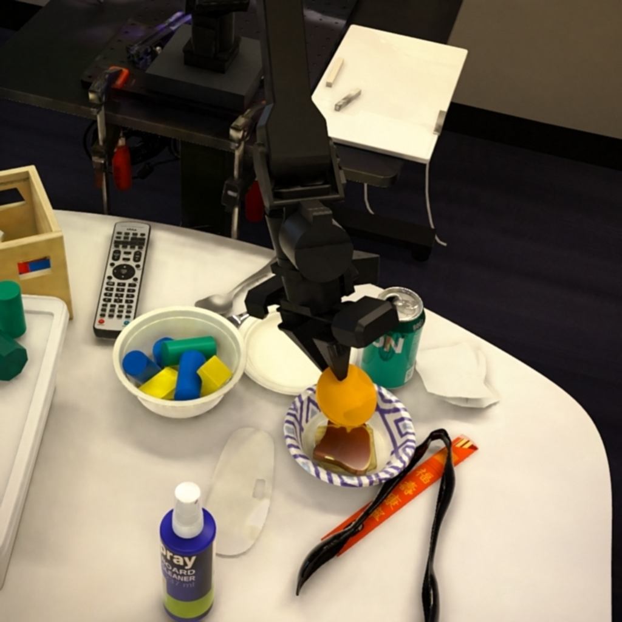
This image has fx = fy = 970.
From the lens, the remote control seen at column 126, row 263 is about 127.7cm away.
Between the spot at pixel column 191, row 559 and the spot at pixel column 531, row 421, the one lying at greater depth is the spot at pixel column 531, row 421.
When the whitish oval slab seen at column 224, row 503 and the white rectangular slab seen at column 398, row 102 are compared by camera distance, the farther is the white rectangular slab.
